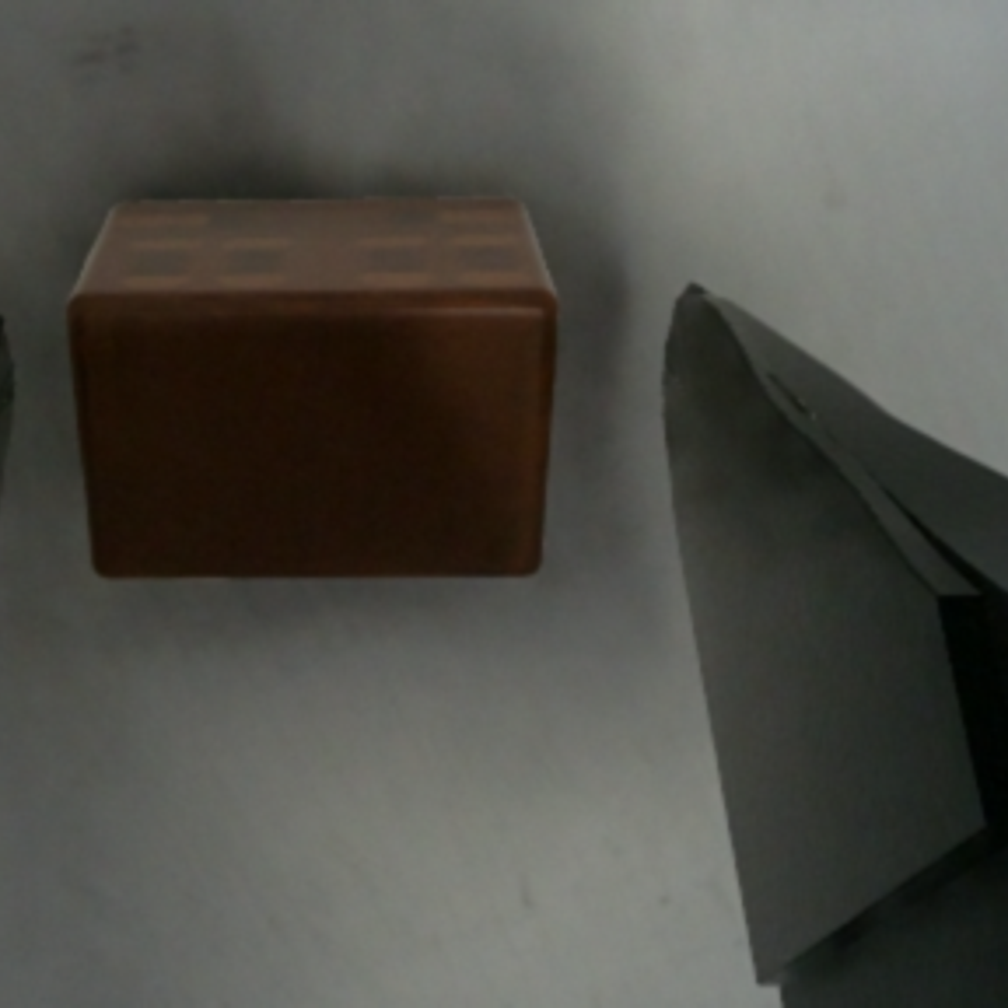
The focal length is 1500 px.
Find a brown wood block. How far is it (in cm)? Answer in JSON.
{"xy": [372, 446], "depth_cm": 14.3}
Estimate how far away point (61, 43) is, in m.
0.157
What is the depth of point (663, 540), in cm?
18.4
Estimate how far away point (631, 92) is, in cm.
15.9
